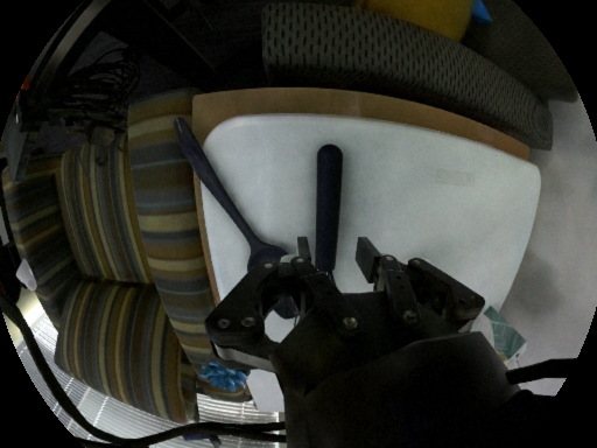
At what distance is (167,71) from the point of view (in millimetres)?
662

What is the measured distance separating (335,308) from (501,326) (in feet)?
1.56

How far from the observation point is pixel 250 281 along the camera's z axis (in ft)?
0.33

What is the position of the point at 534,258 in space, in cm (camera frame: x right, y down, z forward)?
(70.6, 10.3, 34.6)

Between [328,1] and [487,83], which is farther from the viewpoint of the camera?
[328,1]

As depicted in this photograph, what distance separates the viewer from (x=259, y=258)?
22.3cm

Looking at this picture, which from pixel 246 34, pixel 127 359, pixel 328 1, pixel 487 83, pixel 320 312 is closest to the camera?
pixel 320 312

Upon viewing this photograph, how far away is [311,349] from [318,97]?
23.4 centimetres

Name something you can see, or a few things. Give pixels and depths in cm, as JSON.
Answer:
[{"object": "black whisk", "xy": [328, 156], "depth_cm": 17.6}, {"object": "dark spoon", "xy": [183, 128], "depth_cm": 17.8}]

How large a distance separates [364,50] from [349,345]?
306 millimetres

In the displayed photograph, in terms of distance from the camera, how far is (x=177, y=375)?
354 mm

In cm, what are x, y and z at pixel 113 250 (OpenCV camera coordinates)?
(-55.8, 7.9, 47.0)

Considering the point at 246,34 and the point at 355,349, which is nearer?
the point at 355,349

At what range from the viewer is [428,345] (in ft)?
0.12

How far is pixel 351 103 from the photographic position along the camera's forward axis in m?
0.21

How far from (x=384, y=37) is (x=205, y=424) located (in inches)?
16.01

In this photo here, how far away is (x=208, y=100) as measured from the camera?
0.660ft

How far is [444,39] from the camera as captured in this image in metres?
0.18
